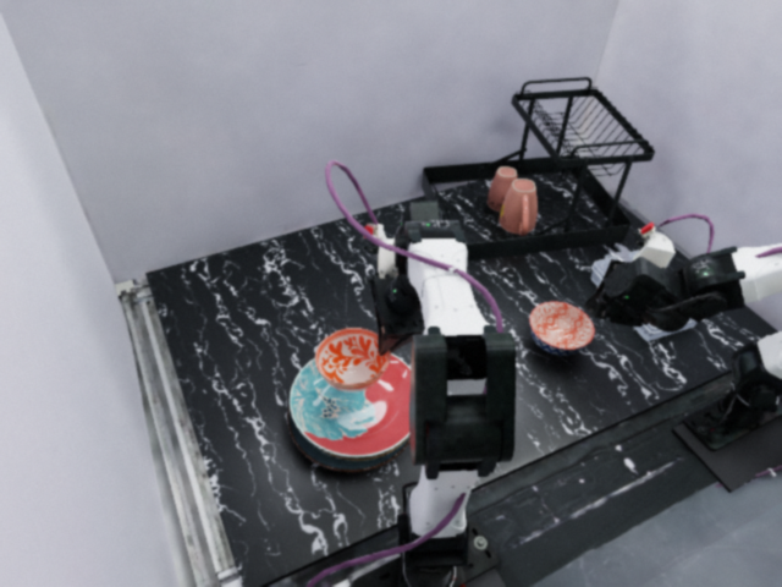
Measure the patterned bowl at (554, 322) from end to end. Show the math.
Physical size ≈ 11.4 cm
Endpoints: (530, 328), (593, 328)
Size in pixels = 593 − 530 = 63 px
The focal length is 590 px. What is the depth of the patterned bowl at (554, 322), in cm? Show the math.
Distance from the camera = focal length × physical size / size in pixels = 590 × 11.4 / 63 = 106.8 cm
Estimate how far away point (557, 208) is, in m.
1.439
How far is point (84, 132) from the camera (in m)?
0.990
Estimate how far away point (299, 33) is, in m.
1.047
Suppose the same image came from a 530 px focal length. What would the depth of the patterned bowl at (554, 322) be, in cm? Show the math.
Distance from the camera = focal length × physical size / size in pixels = 530 × 11.4 / 63 = 95.9 cm
